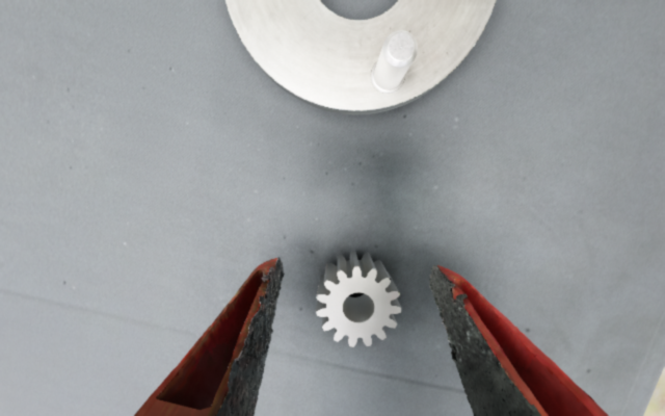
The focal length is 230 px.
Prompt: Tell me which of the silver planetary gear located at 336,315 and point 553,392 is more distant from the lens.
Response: the silver planetary gear located at 336,315

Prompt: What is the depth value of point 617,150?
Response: 5.0 in

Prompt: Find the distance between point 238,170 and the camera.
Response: 5.3 in

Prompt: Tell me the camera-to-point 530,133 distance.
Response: 5.0 in

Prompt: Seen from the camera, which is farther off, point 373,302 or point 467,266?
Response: point 467,266

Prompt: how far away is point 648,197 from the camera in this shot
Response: 5.1 in

